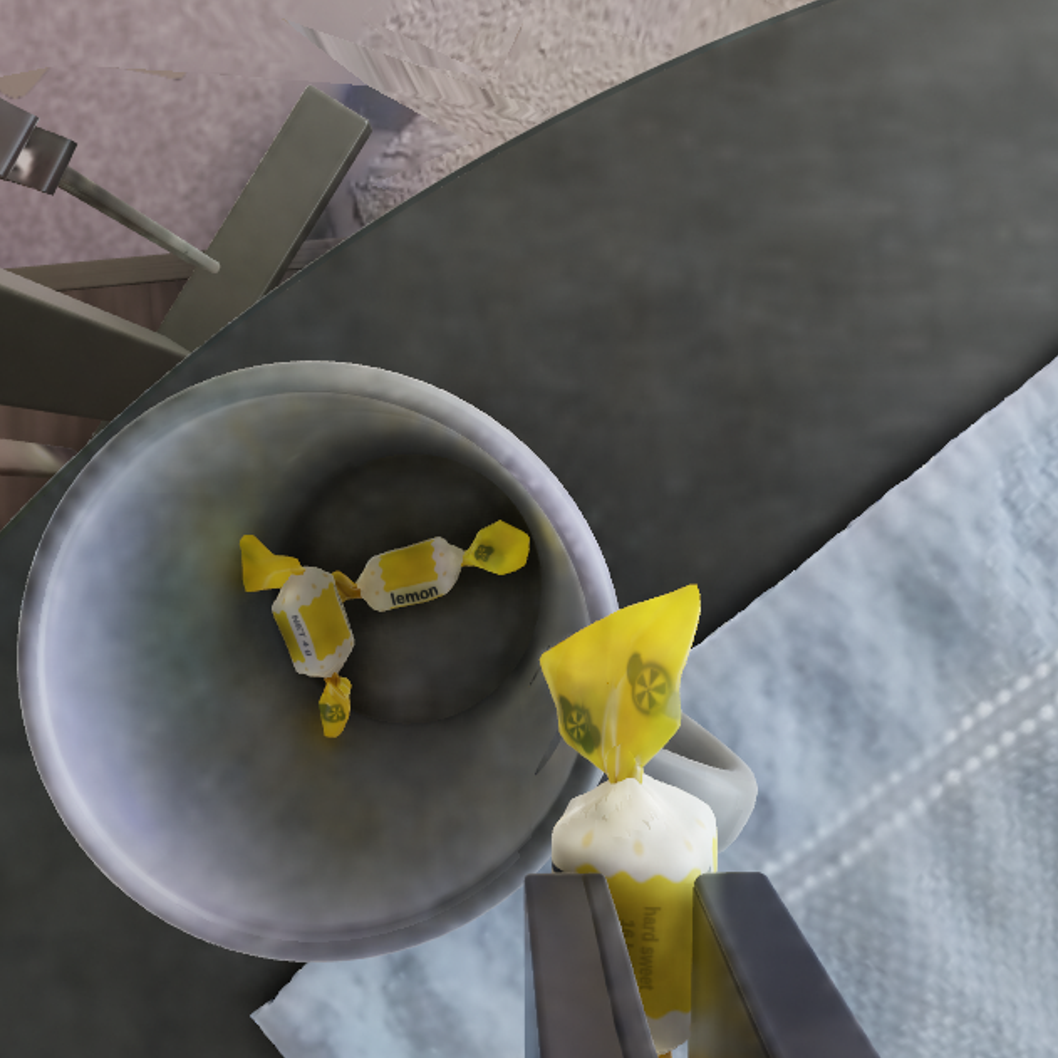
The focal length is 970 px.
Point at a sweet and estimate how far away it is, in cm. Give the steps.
Pixel: (311, 594)
Opposite edges: (283, 639), (343, 607)
Span in the image = sqrt((343 - 283)**2 + (639 - 607)**2) = 68 px
True span ~ 1.5 cm
Distance = focal length * true span / span in the image = 970 * 1.5 / 68 = 21.4 cm
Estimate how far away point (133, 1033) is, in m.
0.254
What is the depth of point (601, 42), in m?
0.974
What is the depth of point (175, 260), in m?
0.998
